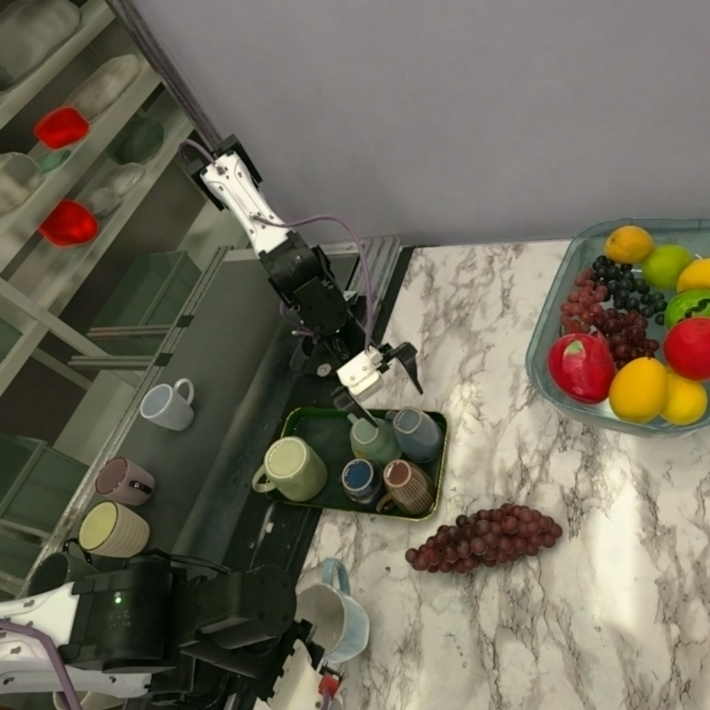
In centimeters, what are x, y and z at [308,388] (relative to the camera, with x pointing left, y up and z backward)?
(9.4, -6.8, -96.9)

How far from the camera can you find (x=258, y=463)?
91.4 cm

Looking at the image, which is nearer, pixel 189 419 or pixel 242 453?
pixel 242 453

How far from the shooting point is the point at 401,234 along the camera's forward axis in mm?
1102

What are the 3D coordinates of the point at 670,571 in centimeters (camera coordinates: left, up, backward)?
(-37.8, -26.0, -57.6)

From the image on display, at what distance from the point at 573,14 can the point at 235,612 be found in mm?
829

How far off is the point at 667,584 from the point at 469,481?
10.54 inches

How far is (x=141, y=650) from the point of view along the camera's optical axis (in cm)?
38.4

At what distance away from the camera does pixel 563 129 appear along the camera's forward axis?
31.28 inches

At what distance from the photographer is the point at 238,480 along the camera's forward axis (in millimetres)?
910

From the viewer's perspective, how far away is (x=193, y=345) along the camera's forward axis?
1204 mm

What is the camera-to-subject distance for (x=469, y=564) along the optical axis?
639 mm

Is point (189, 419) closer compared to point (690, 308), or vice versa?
point (690, 308)

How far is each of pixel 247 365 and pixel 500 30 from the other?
774 millimetres

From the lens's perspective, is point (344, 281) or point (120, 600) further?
point (344, 281)

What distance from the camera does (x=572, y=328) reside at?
28.29 inches

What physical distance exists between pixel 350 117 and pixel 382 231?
0.911 ft
